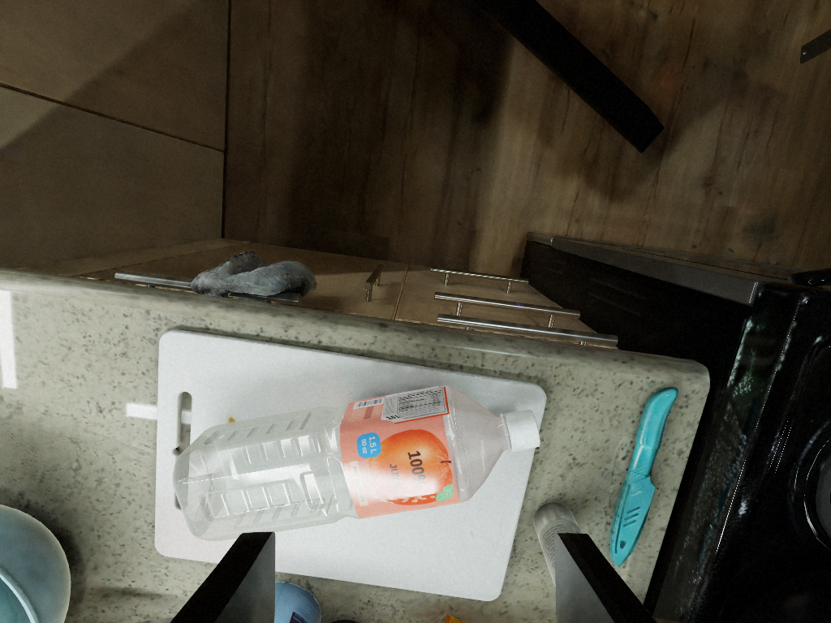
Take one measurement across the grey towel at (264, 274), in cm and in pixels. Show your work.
Physical size ≈ 14.3 cm
Edges: (199, 274), (313, 274)
Size in pixels = 313 - 199 = 114 px
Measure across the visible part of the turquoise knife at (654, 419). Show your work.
Physical size ≈ 8.9 cm
Edges: (638, 472), (665, 387)
Size in pixels = sqrt((665 - 638)^2 + (472 - 387)^2) = 89 px
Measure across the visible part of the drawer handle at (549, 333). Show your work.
Physical size ≈ 20.5 cm
Edges: (436, 319), (617, 342)
Size in pixels = sqrt((617 - 436)^2 + (342 - 319)^2) = 182 px
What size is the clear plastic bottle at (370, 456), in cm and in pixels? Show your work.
Physical size ≈ 27.4 cm
Edges: (173, 488), (509, 435)
Size in pixels = sqrt((509 - 173)^2 + (488 - 435)^2) = 340 px
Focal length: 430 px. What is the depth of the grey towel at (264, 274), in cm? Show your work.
Distance = focal length * physical size / size in pixels = 430 * 14.3 / 114 = 53.9 cm
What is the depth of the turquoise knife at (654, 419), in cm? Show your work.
Distance = focal length * physical size / size in pixels = 430 * 8.9 / 89 = 43.0 cm
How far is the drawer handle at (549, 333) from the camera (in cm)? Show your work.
Distance = focal length * physical size / size in pixels = 430 * 20.5 / 182 = 48.4 cm
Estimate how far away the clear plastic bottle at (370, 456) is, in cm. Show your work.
Distance = focal length * physical size / size in pixels = 430 * 27.4 / 340 = 34.7 cm
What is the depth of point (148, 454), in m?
0.44
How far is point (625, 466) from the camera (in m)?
0.43
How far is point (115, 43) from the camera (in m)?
0.68
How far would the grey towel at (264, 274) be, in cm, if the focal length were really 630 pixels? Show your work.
Distance = focal length * physical size / size in pixels = 630 * 14.3 / 114 = 79.0 cm
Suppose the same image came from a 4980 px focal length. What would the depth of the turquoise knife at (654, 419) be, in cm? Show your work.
Distance = focal length * physical size / size in pixels = 4980 * 8.9 / 89 = 498.0 cm
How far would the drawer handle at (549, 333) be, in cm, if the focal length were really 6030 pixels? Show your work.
Distance = focal length * physical size / size in pixels = 6030 * 20.5 / 182 = 679.2 cm
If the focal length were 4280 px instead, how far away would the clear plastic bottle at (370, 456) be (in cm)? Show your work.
Distance = focal length * physical size / size in pixels = 4280 * 27.4 / 340 = 344.9 cm
